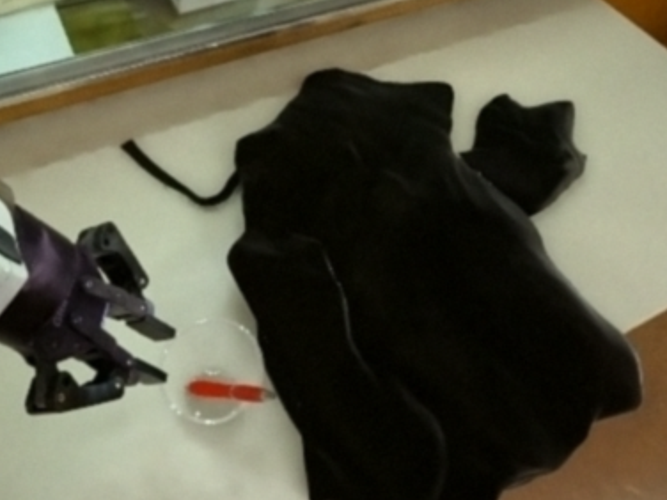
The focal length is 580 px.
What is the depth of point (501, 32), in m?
0.986
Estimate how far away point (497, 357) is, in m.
0.593
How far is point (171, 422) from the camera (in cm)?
56.8
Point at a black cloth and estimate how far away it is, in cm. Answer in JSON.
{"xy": [430, 277], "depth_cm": 63.7}
